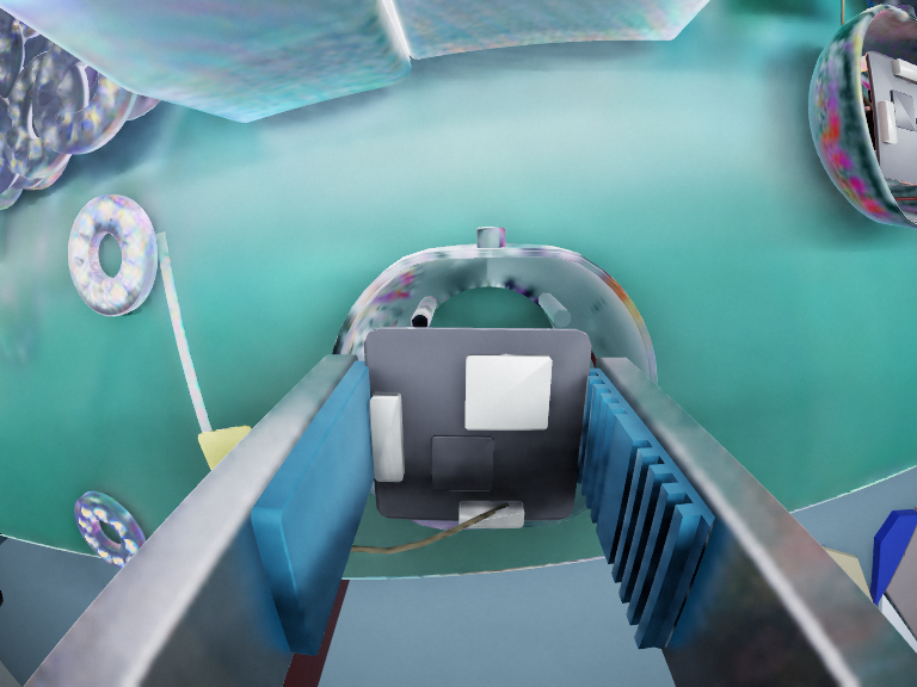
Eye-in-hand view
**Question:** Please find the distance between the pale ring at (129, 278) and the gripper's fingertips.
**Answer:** It measures 121 mm.

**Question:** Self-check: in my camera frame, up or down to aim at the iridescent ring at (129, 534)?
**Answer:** Shift down, then it points at the iridescent ring at (129, 534).

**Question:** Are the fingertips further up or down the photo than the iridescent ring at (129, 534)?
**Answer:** In the photo, the fingertips appear further up.

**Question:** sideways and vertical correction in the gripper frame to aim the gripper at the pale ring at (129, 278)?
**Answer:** The in-plane displacement from the gripper axis to the pale ring at (129, 278) amounts to 109 mm left and 22 mm up.

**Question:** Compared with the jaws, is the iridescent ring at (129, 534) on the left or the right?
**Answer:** Left, as far as I can tell.

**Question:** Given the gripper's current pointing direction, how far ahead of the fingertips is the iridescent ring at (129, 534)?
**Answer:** 47 mm or so.

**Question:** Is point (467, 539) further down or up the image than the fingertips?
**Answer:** Point (467, 539) is further down in the image.

